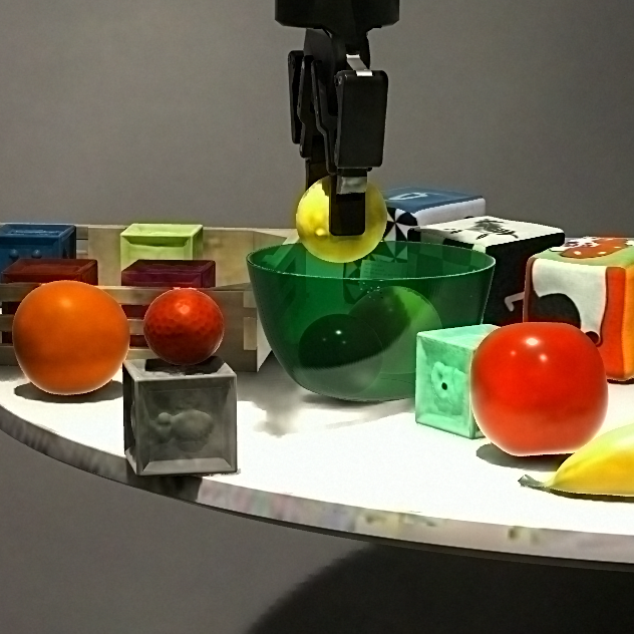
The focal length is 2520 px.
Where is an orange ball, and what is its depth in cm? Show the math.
Position in the image: (47, 336)
Opposite edges: (12, 337), (130, 337)
Apparent size = 130 - 12 = 118 px
Physical size ≈ 7.1 cm
Distance = focal length × physical size / apparent size = 2520 × 7.1 / 118 = 151.6 cm
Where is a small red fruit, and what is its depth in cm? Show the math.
Position in the image: (172, 333)
Opposite edges: (155, 299), (211, 354)
Apparent size = √((211 - 155)² + (354 - 299)²) = 78 px
Physical size ≈ 4.2 cm
Distance = focal length × physical size / apparent size = 2520 × 4.2 / 78 = 135.7 cm
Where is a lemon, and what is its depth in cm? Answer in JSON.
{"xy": [375, 215], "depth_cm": 152.3}
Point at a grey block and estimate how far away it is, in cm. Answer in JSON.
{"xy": [161, 413], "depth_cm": 132.9}
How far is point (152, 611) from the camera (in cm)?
231.7
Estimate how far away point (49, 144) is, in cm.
221.9
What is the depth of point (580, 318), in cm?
158.4
